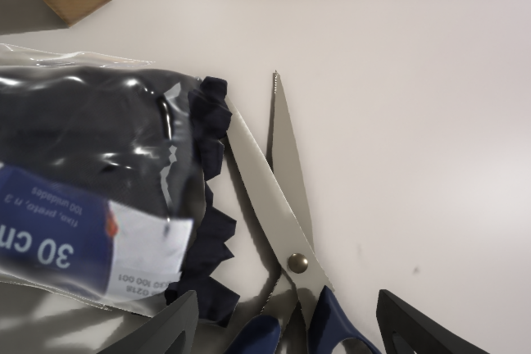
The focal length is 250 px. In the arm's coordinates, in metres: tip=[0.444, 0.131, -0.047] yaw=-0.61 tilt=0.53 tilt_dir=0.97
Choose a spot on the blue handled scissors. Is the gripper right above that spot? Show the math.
Blue handled scissors: at (278, 211)
Where the gripper would land: (284, 287)
Error right in the picture ~ -0.004 m
Error up in the picture ~ 0.040 m
Picture right, in the arm's axes = (cos(yaw), sin(yaw)) = (cos(-0.61), sin(-0.61)) = (0.820, -0.573)
Picture up, in the arm's axes = (-sin(yaw), cos(yaw)) = (0.573, 0.820)
Move = error right * picture right + error up * picture up = -0.004 * (0.820, -0.573) + 0.040 * (0.573, 0.820) = (0.020, 0.035) m
New position = tip + move = (0.444, 0.131) + (0.020, 0.035) = (0.464, 0.166) m
Distance to move = sqrt(0.020**2 + 0.035**2) = 0.040 m
Lined up (within 0.02 m)? 0.040 >= 0.02, so no
